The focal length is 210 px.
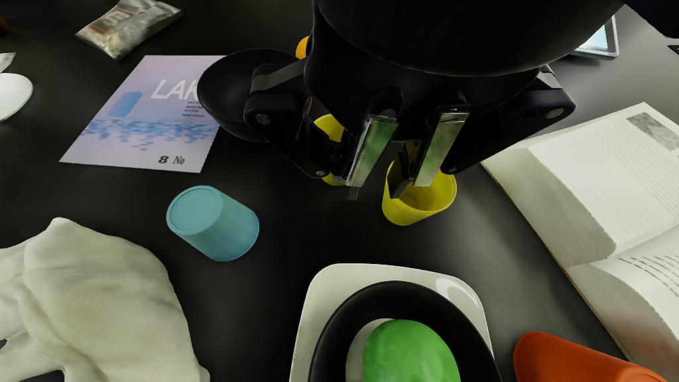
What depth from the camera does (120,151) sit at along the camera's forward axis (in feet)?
1.098

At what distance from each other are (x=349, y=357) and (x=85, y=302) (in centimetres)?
24.7

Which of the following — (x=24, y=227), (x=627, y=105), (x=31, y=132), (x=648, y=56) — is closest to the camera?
(x=24, y=227)

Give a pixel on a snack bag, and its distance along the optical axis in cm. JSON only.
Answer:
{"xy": [129, 19], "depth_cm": 46.6}

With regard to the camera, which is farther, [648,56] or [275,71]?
[648,56]

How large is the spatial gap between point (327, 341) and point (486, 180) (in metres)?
0.325

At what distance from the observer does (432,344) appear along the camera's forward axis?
17.1cm

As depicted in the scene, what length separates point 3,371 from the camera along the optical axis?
0.185 metres

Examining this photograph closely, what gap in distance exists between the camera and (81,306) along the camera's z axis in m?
0.173

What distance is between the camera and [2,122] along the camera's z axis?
0.358m

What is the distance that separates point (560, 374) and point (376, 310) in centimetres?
16.6

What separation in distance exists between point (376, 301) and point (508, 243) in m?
0.206

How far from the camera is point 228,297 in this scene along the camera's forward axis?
0.811 feet

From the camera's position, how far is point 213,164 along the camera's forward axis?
33.1cm

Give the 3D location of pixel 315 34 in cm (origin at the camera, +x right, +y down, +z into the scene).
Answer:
(-0.7, -4.4, 5.9)

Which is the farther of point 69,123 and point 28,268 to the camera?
point 69,123

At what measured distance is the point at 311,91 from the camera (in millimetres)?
75

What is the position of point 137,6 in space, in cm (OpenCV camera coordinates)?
(-51.0, -46.6, 52.2)

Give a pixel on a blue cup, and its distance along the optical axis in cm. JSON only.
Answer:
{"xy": [227, 223], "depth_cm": 21.9}

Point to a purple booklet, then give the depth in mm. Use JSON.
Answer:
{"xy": [172, 117], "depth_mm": 371}
